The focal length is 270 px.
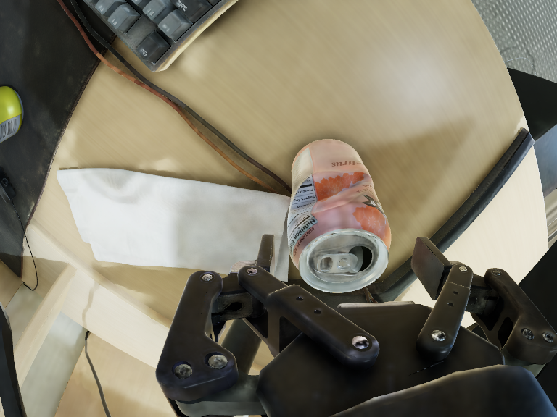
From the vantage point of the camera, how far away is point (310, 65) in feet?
0.65

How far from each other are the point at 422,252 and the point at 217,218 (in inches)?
7.11

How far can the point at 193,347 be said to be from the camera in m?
0.07

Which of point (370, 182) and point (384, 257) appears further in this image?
point (370, 182)

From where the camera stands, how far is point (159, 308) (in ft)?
1.32

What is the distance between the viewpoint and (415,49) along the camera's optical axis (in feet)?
0.60

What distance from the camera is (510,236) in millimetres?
284

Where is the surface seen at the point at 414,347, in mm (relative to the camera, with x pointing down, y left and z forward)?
(43, -43, 71)

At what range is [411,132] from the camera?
0.734ft

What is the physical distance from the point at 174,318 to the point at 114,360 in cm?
61.1

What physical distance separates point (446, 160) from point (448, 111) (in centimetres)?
5.0

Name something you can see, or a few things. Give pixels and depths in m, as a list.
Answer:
- pink can (343, 195): 0.168 m
- red cable (196, 130): 0.230 m

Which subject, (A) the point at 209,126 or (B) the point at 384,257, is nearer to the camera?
(B) the point at 384,257

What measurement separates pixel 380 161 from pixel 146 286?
359 millimetres

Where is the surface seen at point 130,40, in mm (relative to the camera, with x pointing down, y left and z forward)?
(-130, 115, 163)

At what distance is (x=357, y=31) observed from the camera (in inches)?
7.07

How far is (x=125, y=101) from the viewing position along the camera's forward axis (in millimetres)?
219

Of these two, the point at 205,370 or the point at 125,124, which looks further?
the point at 125,124
